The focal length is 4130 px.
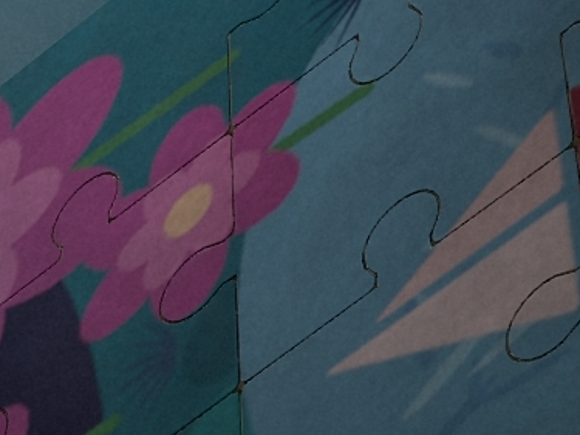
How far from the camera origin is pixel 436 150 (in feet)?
1.416

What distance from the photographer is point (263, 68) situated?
0.470 m

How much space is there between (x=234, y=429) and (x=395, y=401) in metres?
0.025

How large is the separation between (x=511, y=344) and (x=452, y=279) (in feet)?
0.055

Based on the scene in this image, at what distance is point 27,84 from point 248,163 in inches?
2.37

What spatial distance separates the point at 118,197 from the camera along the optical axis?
47.7 cm

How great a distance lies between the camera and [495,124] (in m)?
0.426

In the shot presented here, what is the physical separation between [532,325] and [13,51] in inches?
5.66

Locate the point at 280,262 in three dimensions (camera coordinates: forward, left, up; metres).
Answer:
(0.441, 0.001, -0.005)

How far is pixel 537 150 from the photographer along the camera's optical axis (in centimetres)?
41.8

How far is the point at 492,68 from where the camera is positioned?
1.422 ft

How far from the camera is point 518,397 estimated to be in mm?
394

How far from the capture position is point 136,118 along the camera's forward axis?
485mm

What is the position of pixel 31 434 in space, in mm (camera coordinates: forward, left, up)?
(458, 28, -24)

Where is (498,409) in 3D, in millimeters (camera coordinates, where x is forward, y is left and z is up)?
(395, -20, -18)

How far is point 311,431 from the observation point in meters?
0.417
